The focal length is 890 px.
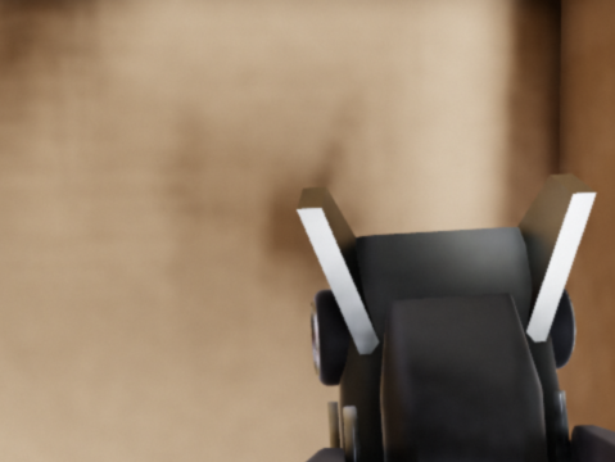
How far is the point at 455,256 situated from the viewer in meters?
0.10

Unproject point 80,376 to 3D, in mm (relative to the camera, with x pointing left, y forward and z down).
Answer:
(45, 178, 29)

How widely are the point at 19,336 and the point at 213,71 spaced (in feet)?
0.21

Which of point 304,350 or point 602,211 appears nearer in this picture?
point 602,211

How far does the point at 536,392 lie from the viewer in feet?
0.32

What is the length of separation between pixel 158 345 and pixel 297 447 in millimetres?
35

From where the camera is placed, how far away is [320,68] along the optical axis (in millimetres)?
176

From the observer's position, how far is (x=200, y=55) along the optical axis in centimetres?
17.5

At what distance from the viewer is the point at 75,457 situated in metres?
0.18

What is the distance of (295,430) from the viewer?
0.595ft

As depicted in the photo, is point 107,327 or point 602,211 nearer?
point 602,211

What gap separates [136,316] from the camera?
0.18 m

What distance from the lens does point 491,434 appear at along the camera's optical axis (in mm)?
96

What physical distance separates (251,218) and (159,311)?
0.084 ft

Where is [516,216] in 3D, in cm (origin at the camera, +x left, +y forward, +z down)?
(-4.3, 18.0, -0.3)

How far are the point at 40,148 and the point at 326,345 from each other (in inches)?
3.69

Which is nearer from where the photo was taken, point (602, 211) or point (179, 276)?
point (602, 211)
